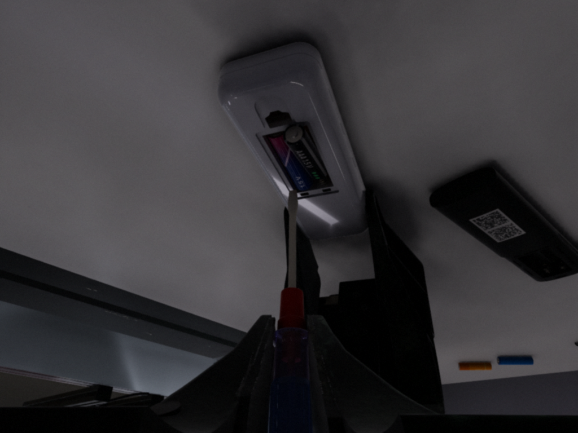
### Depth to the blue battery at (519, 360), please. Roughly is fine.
The depth is 0.55 m.

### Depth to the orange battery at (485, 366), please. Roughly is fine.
The depth is 0.58 m.

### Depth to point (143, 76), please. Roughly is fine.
The depth is 0.19 m.

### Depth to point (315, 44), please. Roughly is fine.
The depth is 0.17 m.

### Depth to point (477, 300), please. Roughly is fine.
The depth is 0.40 m.

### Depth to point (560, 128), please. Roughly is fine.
The depth is 0.21 m.

